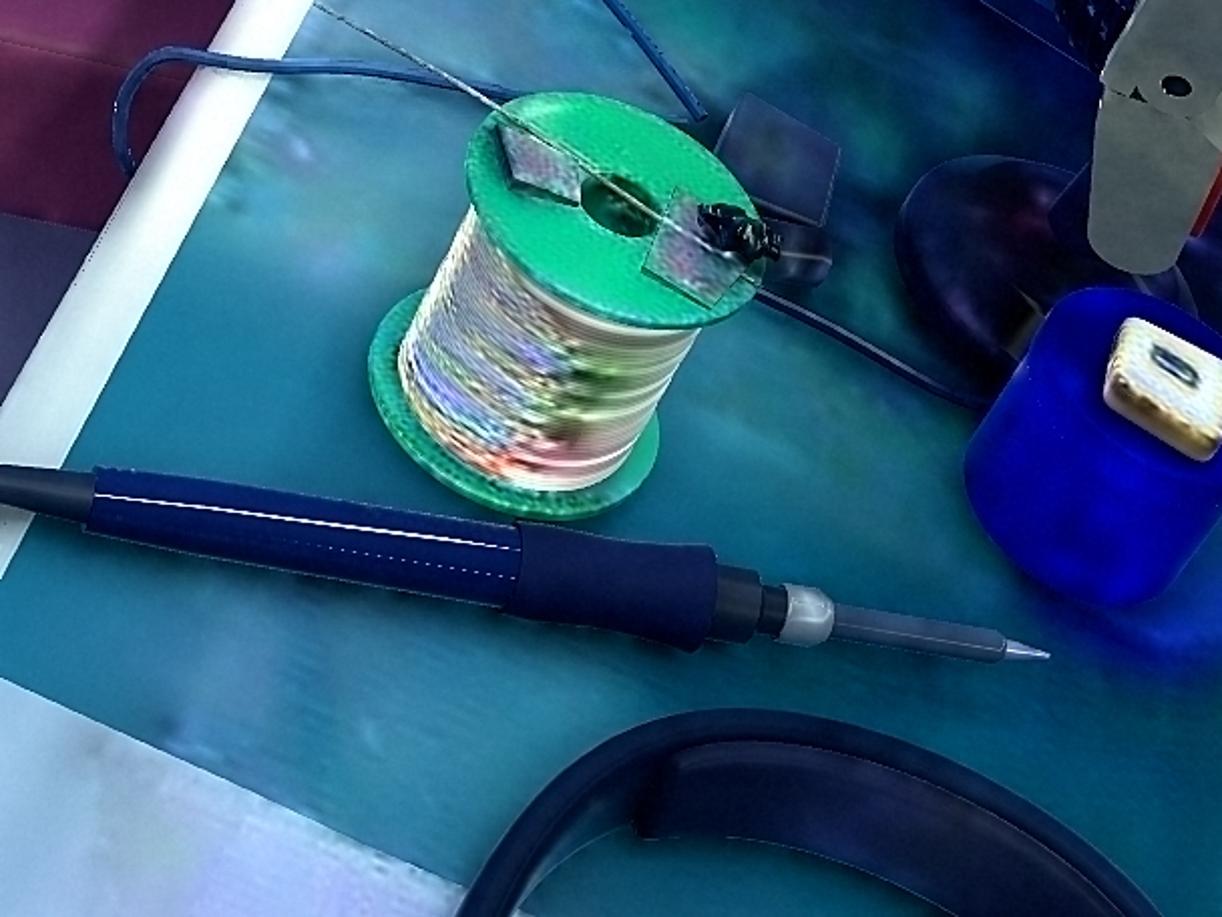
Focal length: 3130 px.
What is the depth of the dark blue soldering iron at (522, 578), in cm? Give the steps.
True size ≈ 1.9 cm
Edge pixels: (518, 617), (530, 523)
Apparent size = sqrt((530 - 518)^2 + (617 - 523)^2) = 95 px
Depth = focal length * true size / apparent size = 3130 * 1.9 / 95 = 62.6 cm
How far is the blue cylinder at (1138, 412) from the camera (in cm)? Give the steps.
True size ≈ 7.3 cm
Edge pixels: (1022, 569), (1205, 324)
Apparent size = sqrt((1205 - 1022)^2 + (569 - 324)^2) = 306 px
Depth = focal length * true size / apparent size = 3130 * 7.3 / 306 = 74.7 cm
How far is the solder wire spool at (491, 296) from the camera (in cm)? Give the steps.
True size ≈ 8.6 cm
Edge pixels: (432, 475), (559, 92)
Apparent size = sqrt((559 - 432)^2 + (475 - 92)^2) = 404 px
Depth = focal length * true size / apparent size = 3130 * 8.6 / 404 = 66.6 cm
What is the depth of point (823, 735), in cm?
61.5
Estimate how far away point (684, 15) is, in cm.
82.9
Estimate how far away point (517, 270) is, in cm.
64.0
